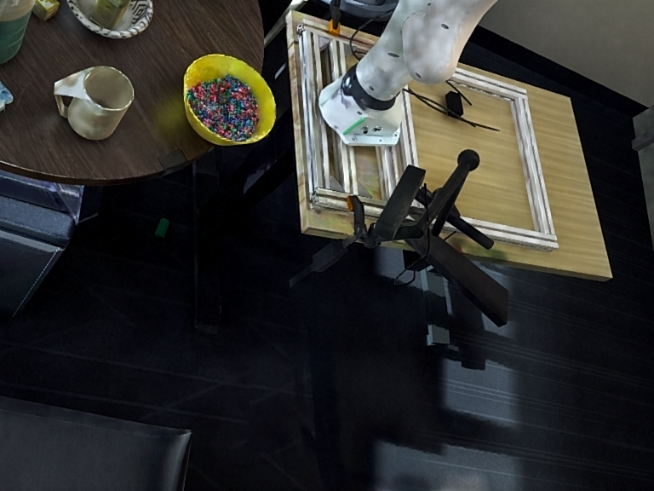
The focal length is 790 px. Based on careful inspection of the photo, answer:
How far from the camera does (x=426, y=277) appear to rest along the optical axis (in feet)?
9.196

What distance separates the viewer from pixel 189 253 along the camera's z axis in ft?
8.104

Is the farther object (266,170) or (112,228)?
(112,228)

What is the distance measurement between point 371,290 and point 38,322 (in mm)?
1141

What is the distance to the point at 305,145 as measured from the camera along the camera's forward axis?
6.060 ft

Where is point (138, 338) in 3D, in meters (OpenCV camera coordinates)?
(-0.544, 0.269, 2.284)

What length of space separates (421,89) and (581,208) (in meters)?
0.596

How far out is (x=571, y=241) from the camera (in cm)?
221.6

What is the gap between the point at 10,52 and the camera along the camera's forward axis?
1.231m

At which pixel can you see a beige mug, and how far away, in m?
[95, 112], 1.206 m

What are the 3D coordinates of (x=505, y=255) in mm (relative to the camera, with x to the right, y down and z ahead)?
(463, 25, 2055)

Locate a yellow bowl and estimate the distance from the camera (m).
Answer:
(244, 72), 1.430 m

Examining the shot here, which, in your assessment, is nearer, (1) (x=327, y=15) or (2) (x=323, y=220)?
(2) (x=323, y=220)

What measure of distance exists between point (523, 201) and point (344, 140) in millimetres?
614

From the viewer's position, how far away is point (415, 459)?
8.639ft

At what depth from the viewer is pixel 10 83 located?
1245 mm

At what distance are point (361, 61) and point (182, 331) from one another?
1.041 metres

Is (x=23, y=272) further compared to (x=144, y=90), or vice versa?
(x=23, y=272)

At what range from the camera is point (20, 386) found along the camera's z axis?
2069mm
